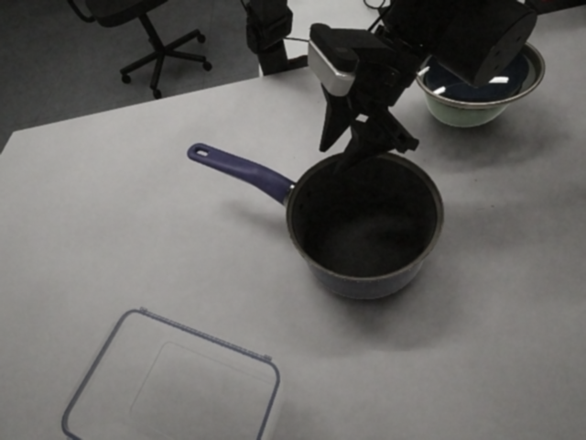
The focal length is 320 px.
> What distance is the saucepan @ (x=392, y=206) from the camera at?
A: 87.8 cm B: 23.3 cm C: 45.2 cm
C
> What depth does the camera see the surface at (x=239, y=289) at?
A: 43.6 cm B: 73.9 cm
A
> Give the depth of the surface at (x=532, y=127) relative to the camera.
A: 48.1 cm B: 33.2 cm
A
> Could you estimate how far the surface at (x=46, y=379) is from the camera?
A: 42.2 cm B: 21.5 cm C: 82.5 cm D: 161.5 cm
A
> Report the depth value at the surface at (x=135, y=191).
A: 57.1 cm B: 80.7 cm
A
